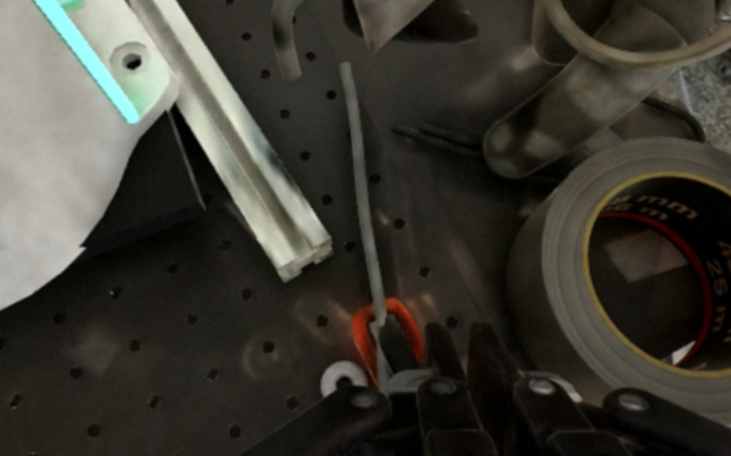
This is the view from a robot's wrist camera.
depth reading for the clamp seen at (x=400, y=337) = 0.213 m.
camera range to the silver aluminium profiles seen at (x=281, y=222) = 0.227 m.
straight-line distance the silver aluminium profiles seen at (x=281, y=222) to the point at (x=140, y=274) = 0.069 m.
